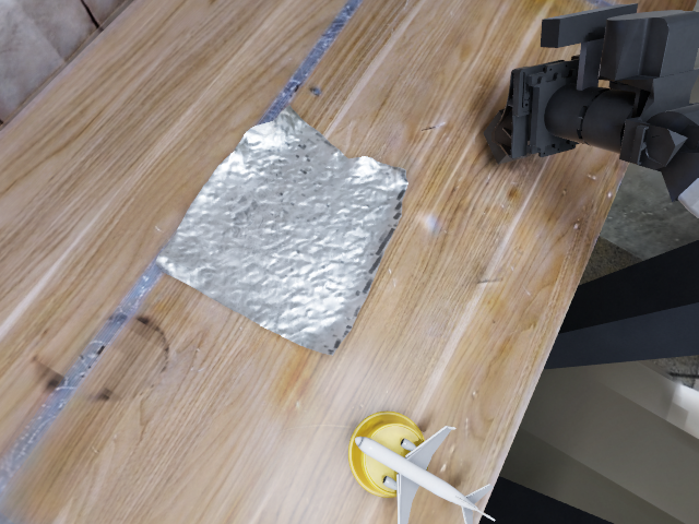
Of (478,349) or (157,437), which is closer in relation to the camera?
(157,437)

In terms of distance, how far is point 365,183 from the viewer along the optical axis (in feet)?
1.93

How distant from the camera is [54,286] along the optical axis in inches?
20.01

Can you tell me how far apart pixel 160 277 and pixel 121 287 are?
0.143 feet

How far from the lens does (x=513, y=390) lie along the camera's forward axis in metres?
0.53

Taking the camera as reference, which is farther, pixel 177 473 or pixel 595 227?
pixel 595 227

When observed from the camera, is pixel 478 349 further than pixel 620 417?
No

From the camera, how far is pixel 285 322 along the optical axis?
522 mm

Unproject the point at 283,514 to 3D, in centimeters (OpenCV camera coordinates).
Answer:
(-7.0, 26.9, 46.8)

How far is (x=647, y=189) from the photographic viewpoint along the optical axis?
1.28 metres

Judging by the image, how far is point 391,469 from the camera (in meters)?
0.45

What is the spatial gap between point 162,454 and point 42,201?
0.34 metres

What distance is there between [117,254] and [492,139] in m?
0.50

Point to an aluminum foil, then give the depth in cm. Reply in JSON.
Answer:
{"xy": [315, 210], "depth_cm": 57.0}

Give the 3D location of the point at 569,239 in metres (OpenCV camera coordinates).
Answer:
(0.300, -0.031, 0.601)

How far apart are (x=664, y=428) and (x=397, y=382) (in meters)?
1.34

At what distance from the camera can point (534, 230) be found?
1.963 feet

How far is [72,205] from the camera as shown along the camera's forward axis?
0.54 metres
